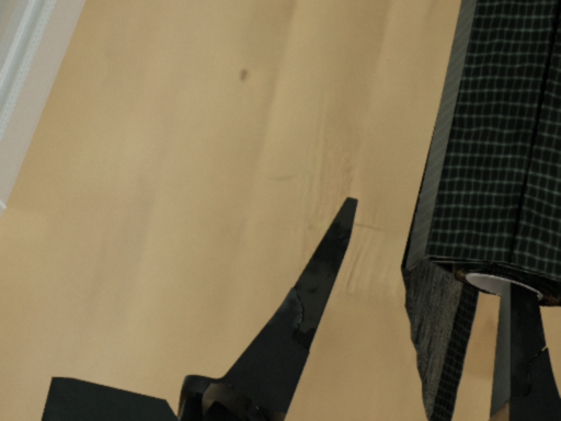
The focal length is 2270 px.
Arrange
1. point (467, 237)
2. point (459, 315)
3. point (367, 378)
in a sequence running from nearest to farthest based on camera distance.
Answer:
point (467, 237), point (459, 315), point (367, 378)

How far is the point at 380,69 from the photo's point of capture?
1.07 meters

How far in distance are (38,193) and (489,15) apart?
0.46m

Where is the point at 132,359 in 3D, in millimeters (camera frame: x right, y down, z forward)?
(-68, 68, 1047)

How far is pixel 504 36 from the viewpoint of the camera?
25.30 inches

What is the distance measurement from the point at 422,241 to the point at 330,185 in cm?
41.6

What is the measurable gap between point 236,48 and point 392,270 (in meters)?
0.13

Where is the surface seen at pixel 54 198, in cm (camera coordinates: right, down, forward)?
(-10.6, -0.5, 106.7)

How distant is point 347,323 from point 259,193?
0.07 meters

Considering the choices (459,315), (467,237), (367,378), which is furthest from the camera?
(367,378)

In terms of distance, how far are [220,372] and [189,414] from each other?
42.7cm

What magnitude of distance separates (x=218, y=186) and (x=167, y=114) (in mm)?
43

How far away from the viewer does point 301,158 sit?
41.93 inches

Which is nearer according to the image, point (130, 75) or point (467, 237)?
point (467, 237)

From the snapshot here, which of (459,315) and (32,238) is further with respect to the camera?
(32,238)

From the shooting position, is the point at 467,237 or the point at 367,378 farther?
the point at 367,378

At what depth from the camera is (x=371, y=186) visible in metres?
1.06

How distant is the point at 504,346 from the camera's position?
0.64 meters

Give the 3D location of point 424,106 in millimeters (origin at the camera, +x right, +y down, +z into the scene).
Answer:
(68, -49, 1068)

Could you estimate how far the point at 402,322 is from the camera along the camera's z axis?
41.10 inches

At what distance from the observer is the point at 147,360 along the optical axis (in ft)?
3.43

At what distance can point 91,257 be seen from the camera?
1.06 m

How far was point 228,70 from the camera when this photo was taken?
107.7 centimetres
